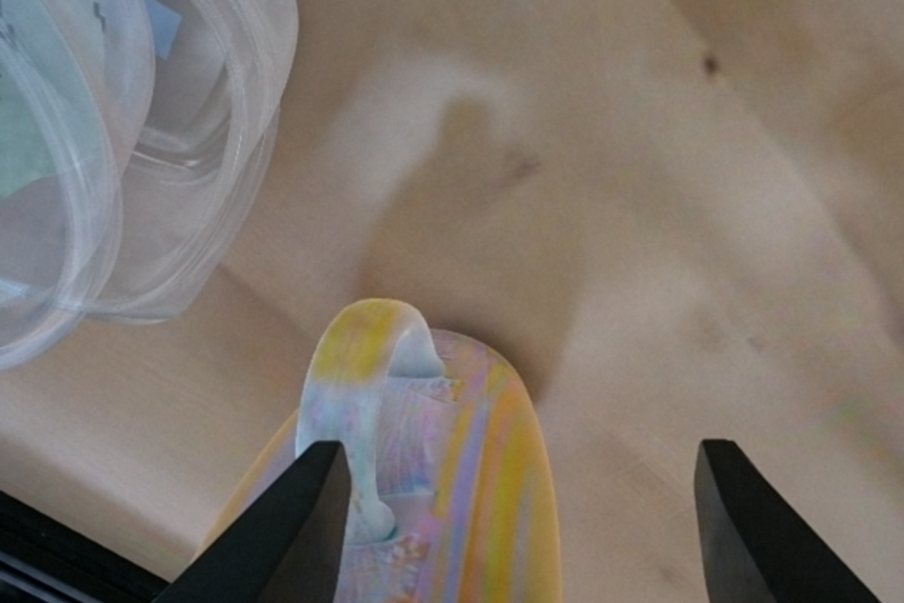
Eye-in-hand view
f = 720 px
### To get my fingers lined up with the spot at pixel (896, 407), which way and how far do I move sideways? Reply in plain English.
Roughly 11 centimeters to the right for the spot at pixel (896, 407).

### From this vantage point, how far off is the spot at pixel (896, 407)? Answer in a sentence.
The spot at pixel (896, 407) sits about 22 centimeters away.

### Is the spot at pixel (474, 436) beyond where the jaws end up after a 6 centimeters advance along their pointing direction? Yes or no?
No.

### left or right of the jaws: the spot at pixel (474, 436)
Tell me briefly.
Easy: left.

